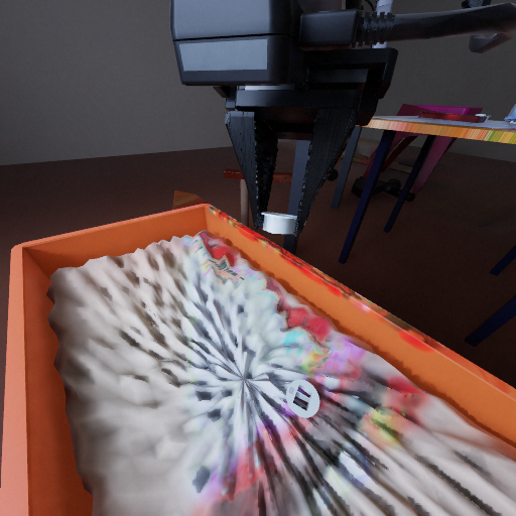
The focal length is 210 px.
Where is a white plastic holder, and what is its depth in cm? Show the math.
Pixel: (310, 406)
Edges: (286, 399), (319, 399)
Apparent span = 319 - 286 = 33 px
Actual span ≈ 3.3 cm
Distance = focal length * actual span / apparent span = 210 * 3.3 / 33 = 21.0 cm
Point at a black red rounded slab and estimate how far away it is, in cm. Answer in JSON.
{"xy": [479, 120], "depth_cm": 49.3}
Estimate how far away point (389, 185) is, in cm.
133.7
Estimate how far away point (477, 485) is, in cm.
16.0
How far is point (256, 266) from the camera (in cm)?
41.6
